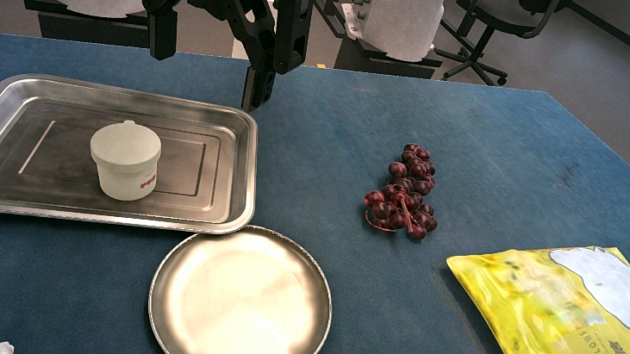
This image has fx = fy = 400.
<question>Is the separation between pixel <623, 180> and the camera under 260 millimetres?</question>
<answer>no</answer>
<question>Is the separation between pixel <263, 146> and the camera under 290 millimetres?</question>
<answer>no</answer>
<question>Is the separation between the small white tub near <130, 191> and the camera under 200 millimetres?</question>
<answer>no</answer>
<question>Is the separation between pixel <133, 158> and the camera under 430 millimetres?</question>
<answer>yes</answer>
